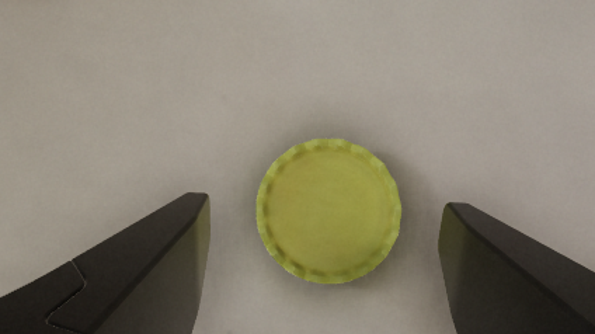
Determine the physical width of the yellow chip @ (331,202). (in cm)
The real-world width of the yellow chip @ (331,202) is close to 3.2 centimeters.

